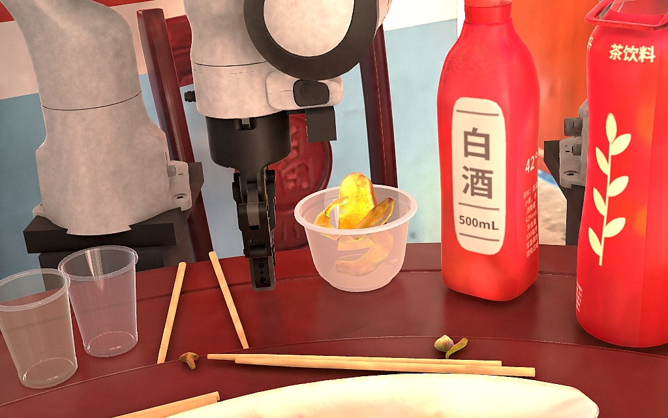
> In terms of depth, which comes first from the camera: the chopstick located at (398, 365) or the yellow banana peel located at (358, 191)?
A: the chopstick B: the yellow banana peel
A
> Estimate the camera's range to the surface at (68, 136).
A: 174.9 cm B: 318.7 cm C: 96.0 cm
C
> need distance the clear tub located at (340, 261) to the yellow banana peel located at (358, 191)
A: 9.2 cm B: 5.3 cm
A
